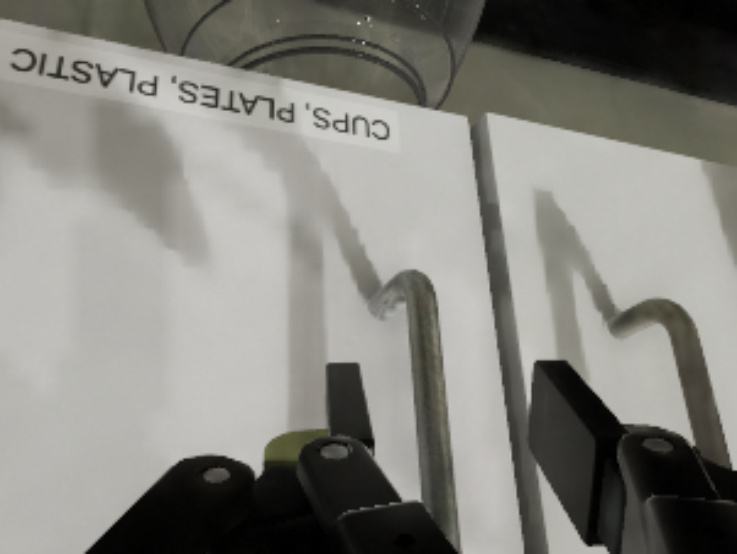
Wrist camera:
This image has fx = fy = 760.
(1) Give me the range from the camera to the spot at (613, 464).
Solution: Roughly 0.132 m.
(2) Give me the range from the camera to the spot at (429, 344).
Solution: Roughly 0.188 m.
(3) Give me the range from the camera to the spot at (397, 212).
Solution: Roughly 0.238 m.
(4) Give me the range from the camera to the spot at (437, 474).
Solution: Roughly 0.176 m.
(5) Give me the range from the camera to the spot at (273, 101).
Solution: Roughly 0.236 m.
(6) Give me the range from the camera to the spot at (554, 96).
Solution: Roughly 0.768 m.
